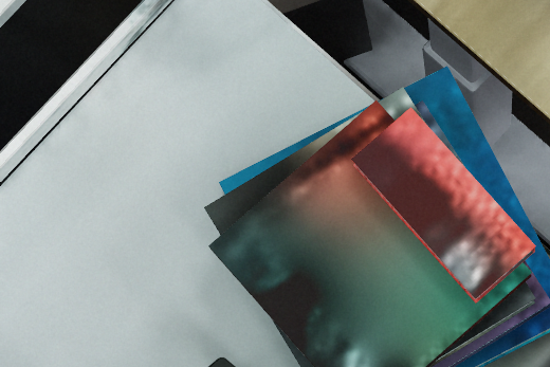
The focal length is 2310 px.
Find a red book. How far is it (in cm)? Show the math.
Position in the image: (472, 246)
Edges: (379, 133), (506, 276)
Apparent size = √((506 − 379)² + (276 − 133)²) = 191 px
Physical size ≈ 14.4 cm
Distance = focal length × physical size / apparent size = 2310 × 14.4 / 191 = 174.2 cm
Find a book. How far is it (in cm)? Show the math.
Position in the image: (384, 295)
Edges: (293, 172), (448, 348)
Apparent size = √((448 − 293)² + (348 − 172)²) = 235 px
Physical size ≈ 18.0 cm
Distance = focal length × physical size / apparent size = 2310 × 18.0 / 235 = 176.9 cm
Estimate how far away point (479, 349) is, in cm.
181.3
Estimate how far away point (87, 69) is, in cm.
186.6
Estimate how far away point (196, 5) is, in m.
1.903
